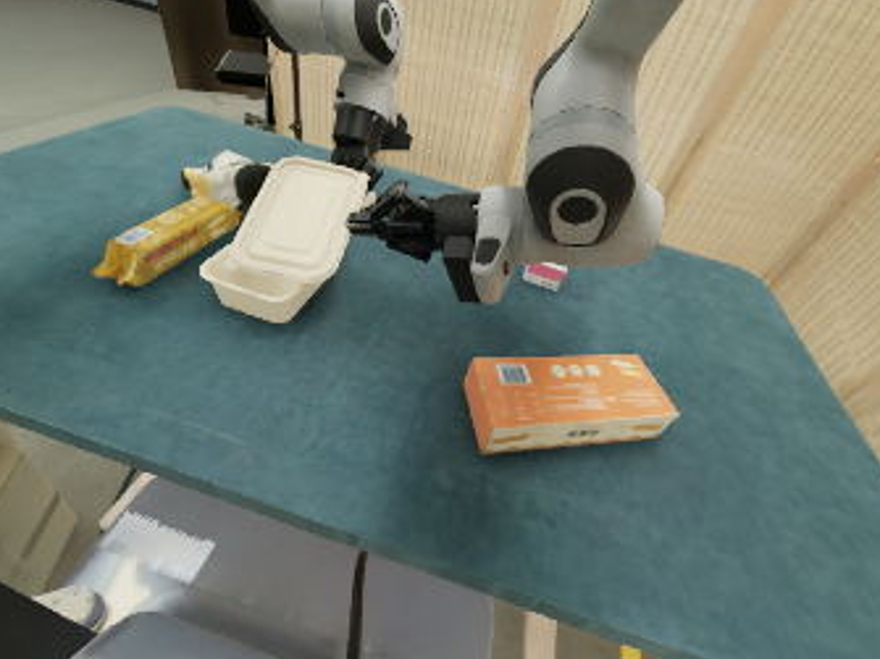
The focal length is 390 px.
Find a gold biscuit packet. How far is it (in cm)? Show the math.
Position in the image: (198, 221)
Edge pixels: (151, 218), (177, 262)
Size in the image = sqrt((177 - 151)^2 + (262 - 218)^2) = 51 px
Actual size ≈ 6.7 cm
Distance from the camera = focal length * actual size / size in the image = 390 * 6.7 / 51 = 51.2 cm
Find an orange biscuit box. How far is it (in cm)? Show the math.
Position in the image: (568, 403)
Edge pixels: (470, 406), (661, 389)
Size in the image = sqrt((661 - 470)^2 + (406 - 389)^2) = 192 px
Actual size ≈ 23.1 cm
Distance from the camera = focal length * actual size / size in the image = 390 * 23.1 / 192 = 46.9 cm
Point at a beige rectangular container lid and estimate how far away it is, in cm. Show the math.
Position in the image: (300, 219)
Edge pixels: (252, 205), (348, 239)
Size in the image = sqrt((348 - 252)^2 + (239 - 205)^2) = 102 px
Actual size ≈ 13.0 cm
Distance from the camera = focal length * actual size / size in the image = 390 * 13.0 / 102 = 49.7 cm
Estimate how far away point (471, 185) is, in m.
1.46
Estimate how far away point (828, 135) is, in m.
1.02
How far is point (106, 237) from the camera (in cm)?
55.9
